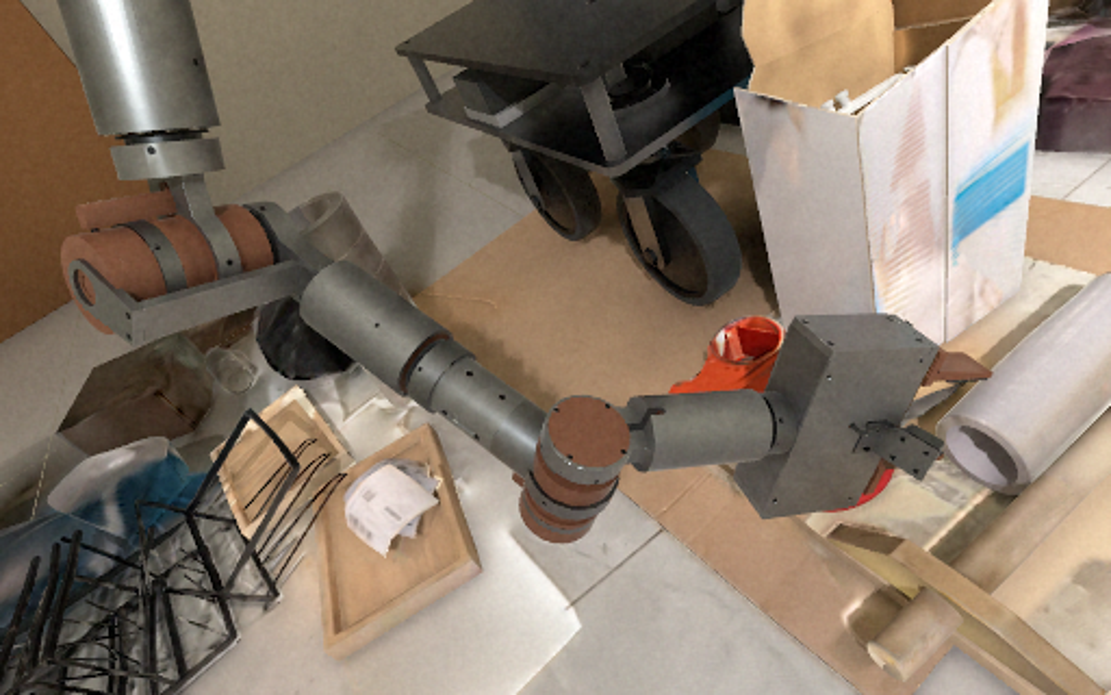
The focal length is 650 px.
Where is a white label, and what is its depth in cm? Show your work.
Location: (376, 517)
Opposite edges: (356, 536), (412, 478)
Size in the image = sqrt((412 - 356)^2 + (536 - 478)^2) = 81 px
Actual size: about 8.9 cm
Depth = focal length * actual size / size in the image = 650 * 8.9 / 81 = 71.4 cm
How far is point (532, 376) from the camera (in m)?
0.89
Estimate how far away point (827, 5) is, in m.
0.58
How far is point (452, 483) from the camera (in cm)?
79.7
